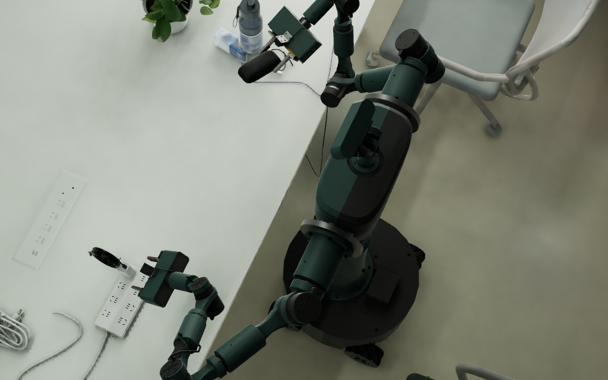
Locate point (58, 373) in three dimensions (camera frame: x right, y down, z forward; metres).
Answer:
(-0.705, 0.527, 2.457)

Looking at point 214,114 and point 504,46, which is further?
point 504,46

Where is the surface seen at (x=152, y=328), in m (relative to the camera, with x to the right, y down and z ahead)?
(-0.443, 0.405, 2.508)

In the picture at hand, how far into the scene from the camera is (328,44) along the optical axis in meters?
2.844

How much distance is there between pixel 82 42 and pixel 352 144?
1.263 meters

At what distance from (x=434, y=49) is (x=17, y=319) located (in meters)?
1.743

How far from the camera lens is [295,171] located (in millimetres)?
2688

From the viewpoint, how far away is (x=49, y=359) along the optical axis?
8.102 ft

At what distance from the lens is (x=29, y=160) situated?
2.676 m

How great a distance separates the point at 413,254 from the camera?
10.193ft

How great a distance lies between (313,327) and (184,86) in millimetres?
953

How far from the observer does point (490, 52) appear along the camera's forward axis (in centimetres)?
318.7

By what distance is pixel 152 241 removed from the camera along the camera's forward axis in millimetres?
2597

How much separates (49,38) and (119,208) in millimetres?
647

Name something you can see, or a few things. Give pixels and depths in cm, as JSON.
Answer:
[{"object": "black case", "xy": [246, 72], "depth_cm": 243.5}, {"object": "white coiled cable", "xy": [13, 319], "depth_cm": 246.9}]

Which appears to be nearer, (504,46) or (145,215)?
(145,215)

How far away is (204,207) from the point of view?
8.658 feet
